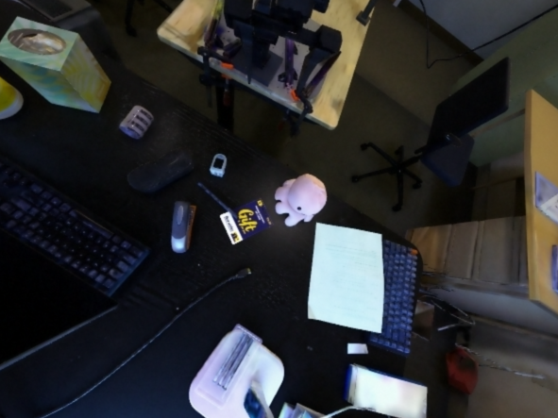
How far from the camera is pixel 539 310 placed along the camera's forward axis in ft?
3.147

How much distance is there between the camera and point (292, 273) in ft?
1.758

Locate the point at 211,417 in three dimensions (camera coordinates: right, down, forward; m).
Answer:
(-0.149, 0.462, 0.407)

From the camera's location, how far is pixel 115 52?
1028 mm

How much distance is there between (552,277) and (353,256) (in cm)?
99.5

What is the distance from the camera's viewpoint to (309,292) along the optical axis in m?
0.534

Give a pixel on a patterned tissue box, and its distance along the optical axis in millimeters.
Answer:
[34, 45], 375 millimeters

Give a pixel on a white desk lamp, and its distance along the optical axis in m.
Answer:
(260, 376), 0.448 m

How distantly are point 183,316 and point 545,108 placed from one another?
2260 millimetres

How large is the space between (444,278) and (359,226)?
1.011 m

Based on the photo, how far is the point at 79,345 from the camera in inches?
15.04

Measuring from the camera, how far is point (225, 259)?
0.496 meters

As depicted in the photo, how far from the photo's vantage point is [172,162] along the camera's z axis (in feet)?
1.537

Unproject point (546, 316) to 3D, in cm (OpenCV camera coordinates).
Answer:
(139.2, 55.8, 97.7)

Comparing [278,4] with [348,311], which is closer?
[278,4]

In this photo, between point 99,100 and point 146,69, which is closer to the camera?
point 99,100

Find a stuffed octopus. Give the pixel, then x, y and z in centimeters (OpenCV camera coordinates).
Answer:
(295, 192), at (4.5, -4.7, 48.4)

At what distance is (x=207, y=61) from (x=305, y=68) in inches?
18.49

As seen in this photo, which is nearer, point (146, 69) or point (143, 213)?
point (143, 213)

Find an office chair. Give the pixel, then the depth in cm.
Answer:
(480, 108), 89.6 cm

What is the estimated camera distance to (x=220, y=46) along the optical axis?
60.2cm

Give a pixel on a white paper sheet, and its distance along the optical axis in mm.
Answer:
(336,287), 547 mm
